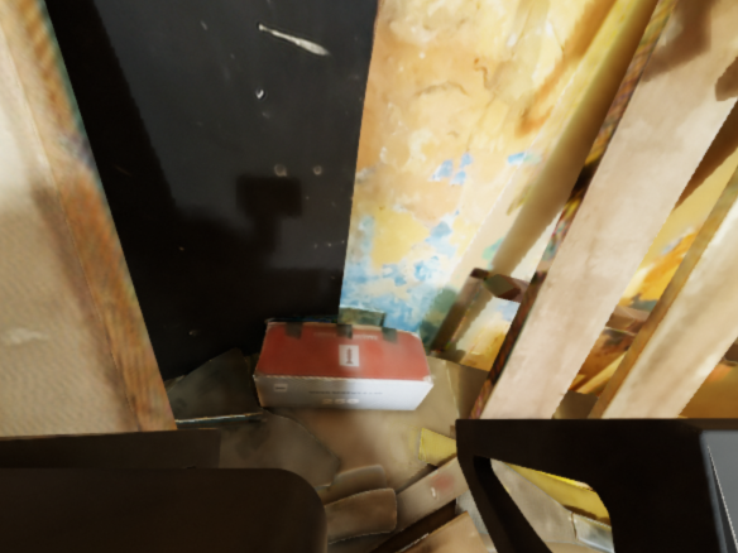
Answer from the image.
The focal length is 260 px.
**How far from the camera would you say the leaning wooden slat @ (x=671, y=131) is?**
19.6 centimetres

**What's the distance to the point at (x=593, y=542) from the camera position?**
24.2 centimetres

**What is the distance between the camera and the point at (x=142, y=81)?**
14.1 centimetres

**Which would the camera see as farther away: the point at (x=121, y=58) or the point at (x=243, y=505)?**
the point at (x=121, y=58)

